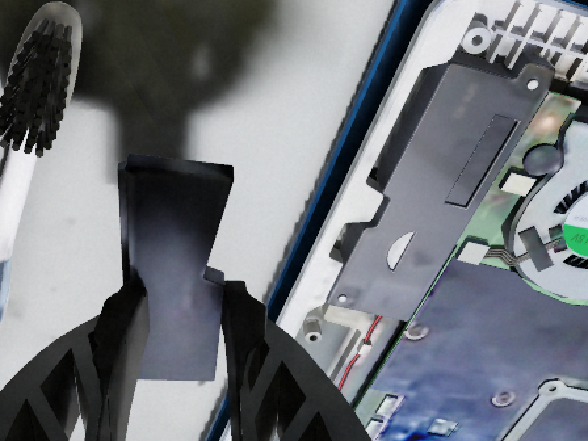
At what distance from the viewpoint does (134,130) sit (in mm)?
174

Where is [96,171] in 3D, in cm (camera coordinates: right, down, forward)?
(-4.9, -1.2, 18.0)

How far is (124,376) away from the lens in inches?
5.06

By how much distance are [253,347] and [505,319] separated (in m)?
0.097

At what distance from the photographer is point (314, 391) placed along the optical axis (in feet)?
0.390

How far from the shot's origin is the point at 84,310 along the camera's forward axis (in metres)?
0.207

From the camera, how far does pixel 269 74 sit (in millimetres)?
170

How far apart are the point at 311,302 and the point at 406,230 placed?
1.26 inches

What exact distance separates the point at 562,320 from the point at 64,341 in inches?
5.33

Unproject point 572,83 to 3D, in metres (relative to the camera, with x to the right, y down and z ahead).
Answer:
(0.061, -0.031, 0.172)

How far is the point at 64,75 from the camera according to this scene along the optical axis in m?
0.146

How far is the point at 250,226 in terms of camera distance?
0.641ft

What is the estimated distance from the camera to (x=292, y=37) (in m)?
0.165

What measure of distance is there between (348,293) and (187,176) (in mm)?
75
